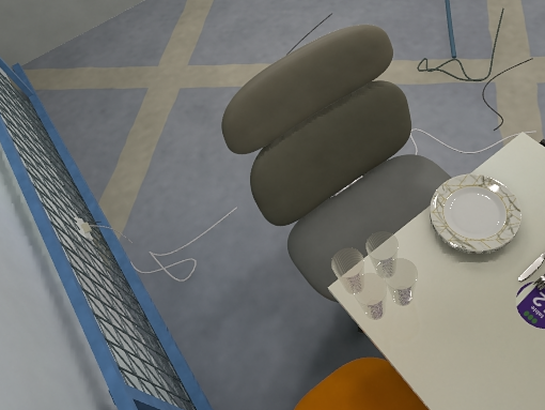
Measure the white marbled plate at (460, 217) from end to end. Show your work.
True size ≈ 25.4 cm
Edge pixels: (429, 212), (521, 212)
Size in the image = 521 − 429 = 92 px
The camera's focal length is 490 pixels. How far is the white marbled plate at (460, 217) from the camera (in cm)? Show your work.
Distance from the camera = focal length × true size / size in the image = 490 × 25.4 / 92 = 135.3 cm
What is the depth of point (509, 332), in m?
1.248
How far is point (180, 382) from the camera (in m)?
1.986
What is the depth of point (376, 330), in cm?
129.6
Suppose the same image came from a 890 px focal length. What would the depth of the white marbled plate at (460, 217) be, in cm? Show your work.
Distance from the camera = focal length × true size / size in the image = 890 × 25.4 / 92 = 245.7 cm
